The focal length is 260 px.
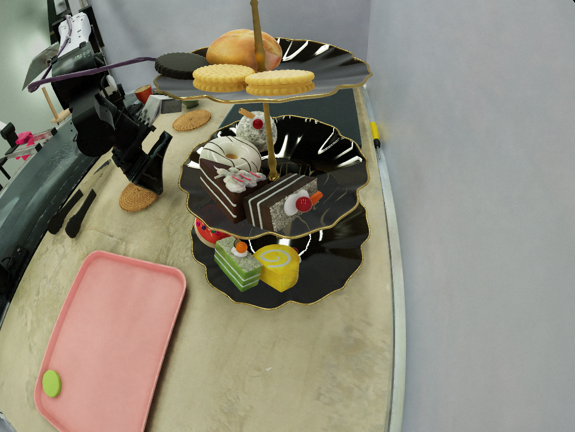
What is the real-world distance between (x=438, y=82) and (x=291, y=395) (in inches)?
15.68

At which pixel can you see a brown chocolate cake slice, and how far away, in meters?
(235, 183), 0.207 meters

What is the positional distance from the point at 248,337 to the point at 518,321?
277 millimetres

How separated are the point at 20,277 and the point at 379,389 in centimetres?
70.0

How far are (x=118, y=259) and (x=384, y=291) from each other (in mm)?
407

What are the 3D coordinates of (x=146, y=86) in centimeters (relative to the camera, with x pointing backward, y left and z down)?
(-74.7, 50.3, -47.3)

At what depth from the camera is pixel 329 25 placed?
0.648 m

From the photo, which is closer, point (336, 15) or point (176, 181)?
point (176, 181)

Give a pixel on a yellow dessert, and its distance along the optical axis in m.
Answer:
(276, 268), 0.288 m

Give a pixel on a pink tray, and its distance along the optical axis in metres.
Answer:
[112,305], 0.302 metres

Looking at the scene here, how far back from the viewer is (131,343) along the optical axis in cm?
26.8

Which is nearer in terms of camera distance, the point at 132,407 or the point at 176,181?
the point at 132,407

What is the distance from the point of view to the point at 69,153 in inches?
23.92

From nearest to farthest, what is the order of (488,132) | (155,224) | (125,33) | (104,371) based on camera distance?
(488,132) < (104,371) < (155,224) < (125,33)

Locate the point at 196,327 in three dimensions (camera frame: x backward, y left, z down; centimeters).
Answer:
(-29.2, 11.6, 14.3)

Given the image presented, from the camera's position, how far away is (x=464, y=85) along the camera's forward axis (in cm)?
18.3

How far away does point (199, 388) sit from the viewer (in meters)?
0.242

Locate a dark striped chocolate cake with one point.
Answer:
(293, 197)

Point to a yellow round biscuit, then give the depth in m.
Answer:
[227, 83], 0.156 m

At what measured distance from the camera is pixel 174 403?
22.7 centimetres

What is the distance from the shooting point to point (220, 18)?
655 millimetres

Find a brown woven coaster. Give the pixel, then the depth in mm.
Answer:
[181, 124], 606 mm

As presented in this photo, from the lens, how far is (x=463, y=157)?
197mm
